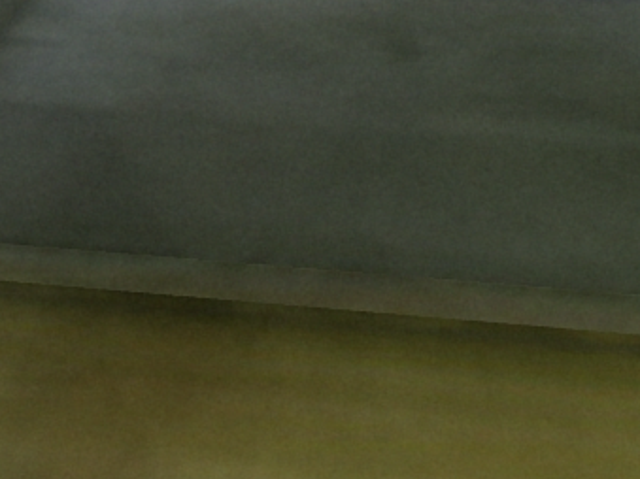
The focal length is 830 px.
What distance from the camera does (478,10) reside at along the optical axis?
0.27 meters

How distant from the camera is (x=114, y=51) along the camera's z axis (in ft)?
0.80

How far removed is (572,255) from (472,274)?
0.02 meters

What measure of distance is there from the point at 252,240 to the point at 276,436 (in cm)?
4.2

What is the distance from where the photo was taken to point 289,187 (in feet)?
0.64

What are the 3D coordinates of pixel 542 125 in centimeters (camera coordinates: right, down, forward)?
(5.7, -2.9, 21.7)

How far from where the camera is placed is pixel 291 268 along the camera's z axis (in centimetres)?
17.5

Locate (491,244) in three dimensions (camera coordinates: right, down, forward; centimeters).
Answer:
(3.7, 0.1, 18.2)

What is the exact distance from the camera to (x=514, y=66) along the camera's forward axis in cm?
24.0

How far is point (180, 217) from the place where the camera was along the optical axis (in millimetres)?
186

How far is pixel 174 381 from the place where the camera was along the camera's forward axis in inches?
6.91

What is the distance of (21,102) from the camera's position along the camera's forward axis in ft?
0.72

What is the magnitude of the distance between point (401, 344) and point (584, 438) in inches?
1.66

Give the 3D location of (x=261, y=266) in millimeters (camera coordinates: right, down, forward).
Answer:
(-13, 6, 176)

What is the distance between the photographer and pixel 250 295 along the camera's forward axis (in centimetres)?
18.1

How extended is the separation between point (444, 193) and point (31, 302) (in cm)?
10.0
